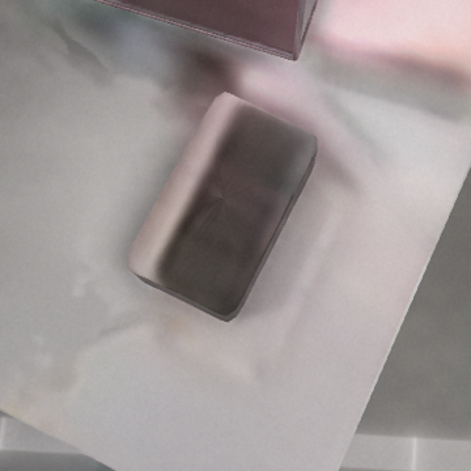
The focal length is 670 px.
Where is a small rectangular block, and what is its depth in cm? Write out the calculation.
Pixel: (209, 250)
Endpoints: (176, 298), (270, 113)
Size in the image = sqrt((270 - 176)**2 + (298 - 113)**2) = 208 px
Actual size ~ 11.3 cm
Depth = focal length * actual size / size in the image = 670 * 11.3 / 208 = 36.4 cm
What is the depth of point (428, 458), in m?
1.082
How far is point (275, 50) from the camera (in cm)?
41.6
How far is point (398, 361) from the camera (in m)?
1.114
